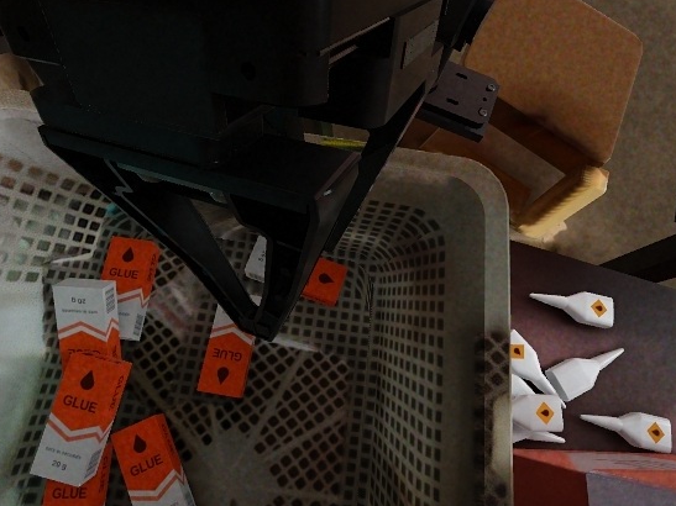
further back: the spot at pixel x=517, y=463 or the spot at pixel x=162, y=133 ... the spot at pixel x=517, y=463
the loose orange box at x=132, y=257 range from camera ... 341 millimeters
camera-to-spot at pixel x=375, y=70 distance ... 78 millimeters
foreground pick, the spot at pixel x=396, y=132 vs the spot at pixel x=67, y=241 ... the spot at pixel x=396, y=132
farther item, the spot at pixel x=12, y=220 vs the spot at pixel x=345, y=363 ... the spot at pixel x=345, y=363
